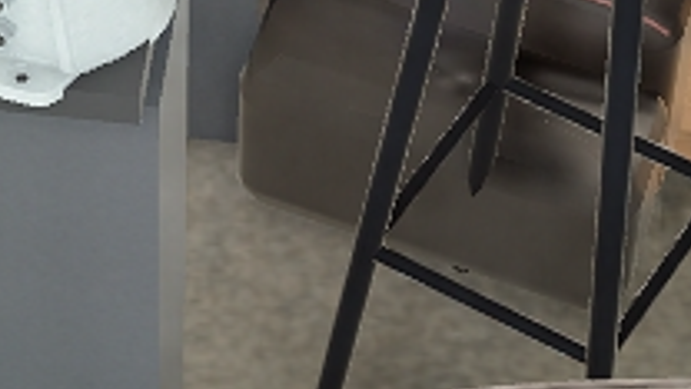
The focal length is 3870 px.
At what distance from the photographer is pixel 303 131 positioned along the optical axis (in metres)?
3.148

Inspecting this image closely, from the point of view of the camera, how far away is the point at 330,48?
3146 mm

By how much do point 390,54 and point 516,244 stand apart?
0.607 feet

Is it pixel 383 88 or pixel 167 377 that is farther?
pixel 383 88

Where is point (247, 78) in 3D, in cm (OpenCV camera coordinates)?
(-8.0, -9.5, 314.6)

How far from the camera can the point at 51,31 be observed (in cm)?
227.3

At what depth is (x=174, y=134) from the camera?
8.044ft

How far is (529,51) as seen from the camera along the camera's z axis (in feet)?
10.364

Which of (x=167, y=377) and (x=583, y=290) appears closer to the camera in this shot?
(x=167, y=377)

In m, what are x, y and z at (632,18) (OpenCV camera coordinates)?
(0.192, -0.117, 2.587)

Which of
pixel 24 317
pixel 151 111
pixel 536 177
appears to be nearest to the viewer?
pixel 151 111

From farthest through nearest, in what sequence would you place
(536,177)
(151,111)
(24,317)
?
(536,177) > (24,317) > (151,111)

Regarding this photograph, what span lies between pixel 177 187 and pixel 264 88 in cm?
61.9

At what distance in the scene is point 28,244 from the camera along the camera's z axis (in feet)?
7.978

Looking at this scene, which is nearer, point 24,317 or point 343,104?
point 24,317

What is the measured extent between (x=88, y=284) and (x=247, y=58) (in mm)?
741

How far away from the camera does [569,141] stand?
121.82 inches

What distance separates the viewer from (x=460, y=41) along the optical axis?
3156mm

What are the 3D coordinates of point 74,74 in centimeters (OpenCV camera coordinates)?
(-16.0, -7.1, 229.2)

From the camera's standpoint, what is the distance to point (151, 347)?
2502mm

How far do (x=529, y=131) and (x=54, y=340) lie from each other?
0.696 metres

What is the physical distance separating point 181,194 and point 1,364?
6.42 inches

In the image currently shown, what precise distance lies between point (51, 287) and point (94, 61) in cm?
22.0
